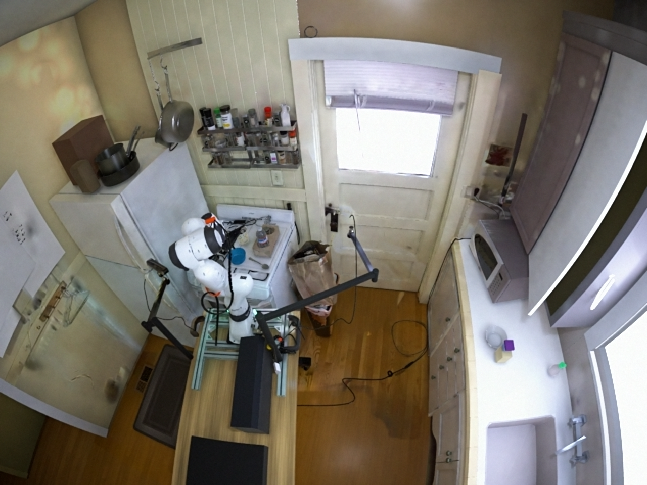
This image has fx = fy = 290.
Question: Between the cupboard door at x=447, y=291 and the drawer at x=450, y=344, which is further from where the shot was taken? Use a full sentence.
Answer: Of the two, the drawer at x=450, y=344 and the cupboard door at x=447, y=291, the farther is the cupboard door.

Question: Can you see whether the long black box at x=258, y=378 or the freezer door at x=94, y=233 is farther from the camera? Use a full sentence.
Answer: Between the long black box at x=258, y=378 and the freezer door at x=94, y=233, the one lying at greater depth is the freezer door.

Question: Where along the depth axis is the surface at x=557, y=296, counting from the camera? Measure in m. Use a full sentence.
Answer: Looking through the camera, the surface at x=557, y=296 is about 1.03 m away.

Question: Has the surface at x=397, y=22 got more than 0.8 m of space between it and the camera?
Answer: yes

Question: From this vantage point, how far off is the surface at x=278, y=357? Measure in m. Use a full sentence.
Answer: The camera sees the surface at x=278, y=357 at a depth of 1.36 m.

